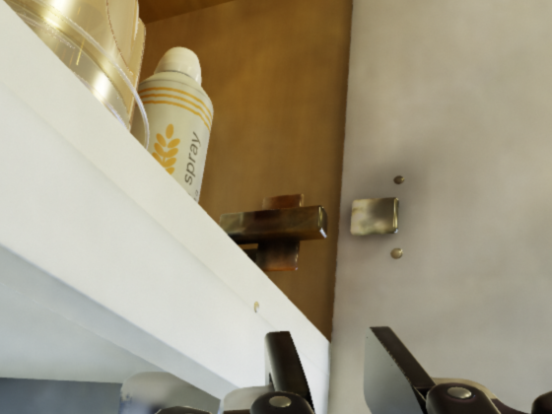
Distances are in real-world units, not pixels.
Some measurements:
The spot at pixel [218, 194] lies at a distance from the spot at pixel [532, 265] of about 19.6 centimetres.
The spot at pixel [325, 93] lies at a distance from the spot at pixel [410, 193] of about 10.5 centimetres.
The spot at pixel [282, 90] lies at a distance from the spot at pixel [137, 314] of about 30.0 centimetres.
The spot at pixel [532, 265] lies at roughly 31.8 centimetres from the camera.
The range from the camera to the spot at pixel [450, 102] is 37.9 centimetres.
The camera is separated from the spot at pixel [137, 314] by 16.3 centimetres.
Seen from the camera, the spot at pixel [325, 93] lies at a depth of 42.4 centimetres.
